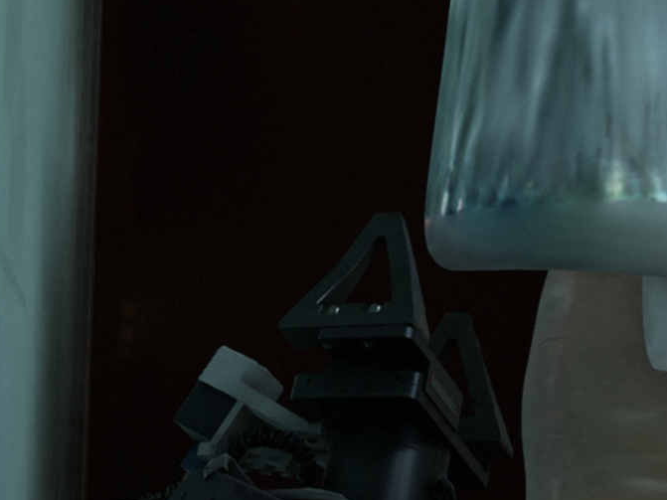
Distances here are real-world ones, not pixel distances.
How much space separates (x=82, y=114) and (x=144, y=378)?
0.652 feet

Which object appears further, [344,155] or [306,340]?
[344,155]

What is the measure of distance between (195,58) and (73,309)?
0.804 ft

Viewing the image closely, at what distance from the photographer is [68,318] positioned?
1247 millimetres

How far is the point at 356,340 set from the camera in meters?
0.85

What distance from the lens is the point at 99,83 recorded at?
1.39 meters

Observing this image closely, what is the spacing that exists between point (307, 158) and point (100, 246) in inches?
6.63

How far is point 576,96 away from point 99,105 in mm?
614

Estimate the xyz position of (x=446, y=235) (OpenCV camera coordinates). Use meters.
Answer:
(0.054, -0.007, 0.894)

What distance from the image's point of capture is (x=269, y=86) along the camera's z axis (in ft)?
4.65

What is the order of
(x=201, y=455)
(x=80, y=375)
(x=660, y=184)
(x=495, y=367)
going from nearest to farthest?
(x=660, y=184) < (x=201, y=455) < (x=80, y=375) < (x=495, y=367)

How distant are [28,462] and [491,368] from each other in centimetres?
45.3

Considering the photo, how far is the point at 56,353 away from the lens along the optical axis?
1.17 m

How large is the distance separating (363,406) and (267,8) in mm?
634

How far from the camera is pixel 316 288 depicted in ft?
2.88

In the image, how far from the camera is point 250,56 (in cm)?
142.4

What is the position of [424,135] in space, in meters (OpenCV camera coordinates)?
(0.069, -0.087, 1.415)

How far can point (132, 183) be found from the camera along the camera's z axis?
1396mm

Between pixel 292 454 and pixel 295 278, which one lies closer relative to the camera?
pixel 292 454

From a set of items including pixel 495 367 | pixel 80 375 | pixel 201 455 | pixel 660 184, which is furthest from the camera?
pixel 495 367

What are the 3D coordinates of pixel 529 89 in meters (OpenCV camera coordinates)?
(0.092, -0.075, 0.881)

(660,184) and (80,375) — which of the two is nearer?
(660,184)

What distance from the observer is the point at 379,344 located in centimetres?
84.6
